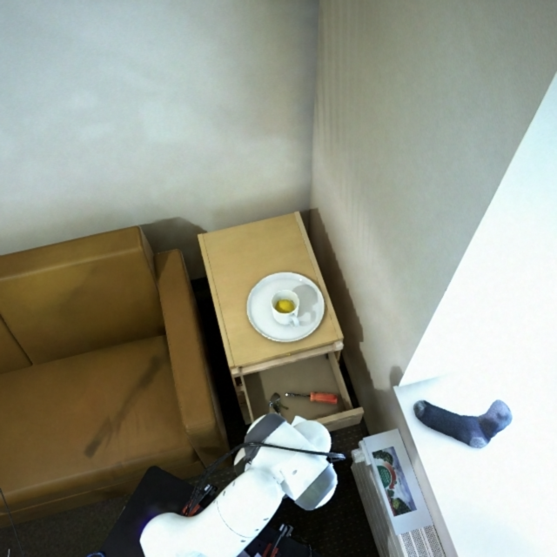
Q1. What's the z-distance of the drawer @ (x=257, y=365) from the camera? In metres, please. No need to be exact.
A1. 1.9 m

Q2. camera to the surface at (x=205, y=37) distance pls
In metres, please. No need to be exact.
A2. 1.6 m

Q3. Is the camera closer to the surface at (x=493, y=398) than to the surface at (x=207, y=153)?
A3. yes

